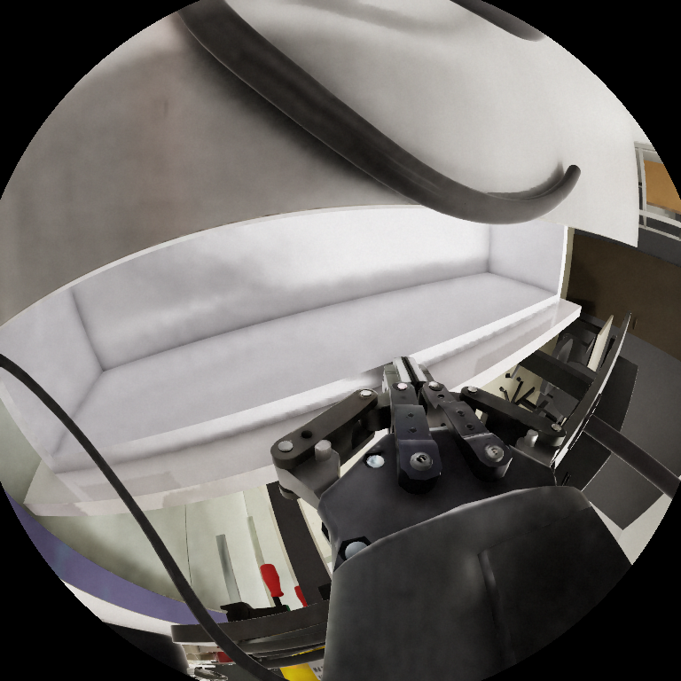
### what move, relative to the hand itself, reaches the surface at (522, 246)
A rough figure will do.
22 centimeters right, 10 centimeters up, 18 centimeters forward

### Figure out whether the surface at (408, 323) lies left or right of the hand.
right

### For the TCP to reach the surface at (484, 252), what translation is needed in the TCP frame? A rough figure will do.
18 centimeters right, 9 centimeters up, 23 centimeters forward

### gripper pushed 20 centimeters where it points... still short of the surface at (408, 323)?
no

